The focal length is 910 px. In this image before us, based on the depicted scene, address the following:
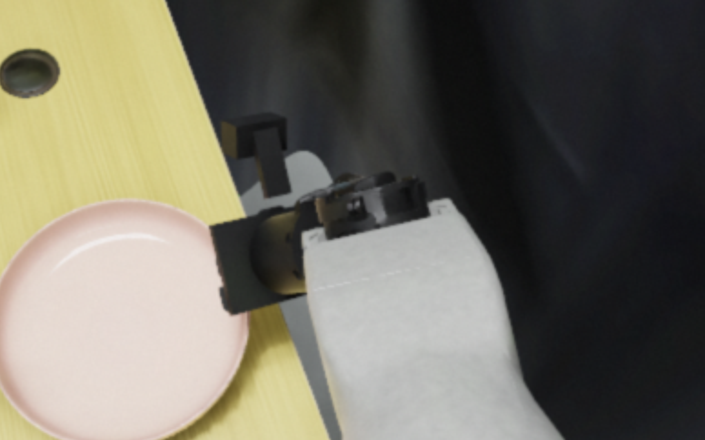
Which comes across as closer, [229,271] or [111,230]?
[229,271]

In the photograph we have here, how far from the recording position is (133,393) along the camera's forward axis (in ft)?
2.296

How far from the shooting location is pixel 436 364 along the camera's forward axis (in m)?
0.391

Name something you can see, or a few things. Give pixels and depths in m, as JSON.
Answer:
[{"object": "pink plate", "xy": [151, 355], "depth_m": 0.715}]

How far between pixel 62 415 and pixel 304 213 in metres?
0.263

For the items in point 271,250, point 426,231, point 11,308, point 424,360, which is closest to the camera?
point 424,360

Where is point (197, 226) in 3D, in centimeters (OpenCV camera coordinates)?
(-12.8, 0.5, 74.5)

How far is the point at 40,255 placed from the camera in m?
0.737

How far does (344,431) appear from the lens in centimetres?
40.2

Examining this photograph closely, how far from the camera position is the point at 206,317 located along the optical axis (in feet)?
2.402

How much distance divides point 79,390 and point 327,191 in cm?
26.8

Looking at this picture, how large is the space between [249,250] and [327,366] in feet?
0.776

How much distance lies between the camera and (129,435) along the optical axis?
680 mm

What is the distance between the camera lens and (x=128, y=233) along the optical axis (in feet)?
2.491

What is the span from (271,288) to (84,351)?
0.180 meters

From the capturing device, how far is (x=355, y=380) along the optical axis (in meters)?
0.403

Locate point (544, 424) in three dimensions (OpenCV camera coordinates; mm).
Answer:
(74, 80, 370)

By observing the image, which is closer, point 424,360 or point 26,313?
point 424,360
